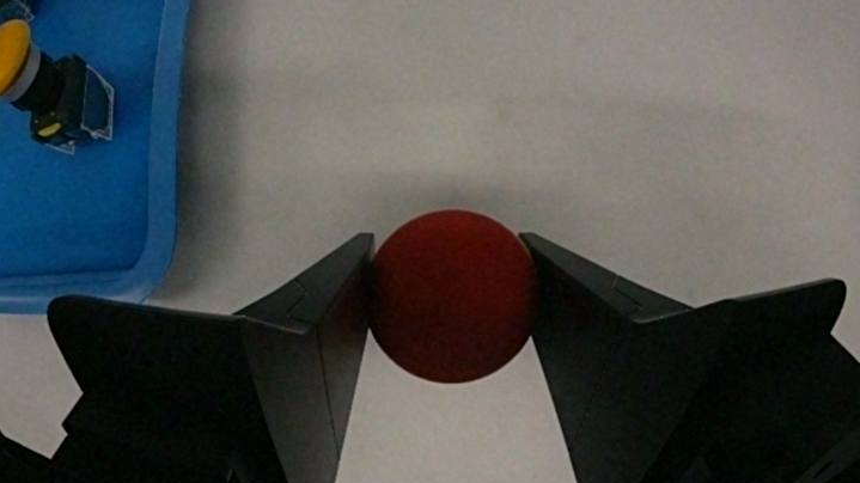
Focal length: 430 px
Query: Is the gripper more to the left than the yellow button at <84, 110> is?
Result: no
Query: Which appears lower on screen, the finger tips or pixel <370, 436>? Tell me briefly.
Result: Pixel <370, 436> is lower in the picture.
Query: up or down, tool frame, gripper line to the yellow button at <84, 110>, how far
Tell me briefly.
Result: 3.1 cm up relative to the gripper axis.
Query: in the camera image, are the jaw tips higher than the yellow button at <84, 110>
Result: No.
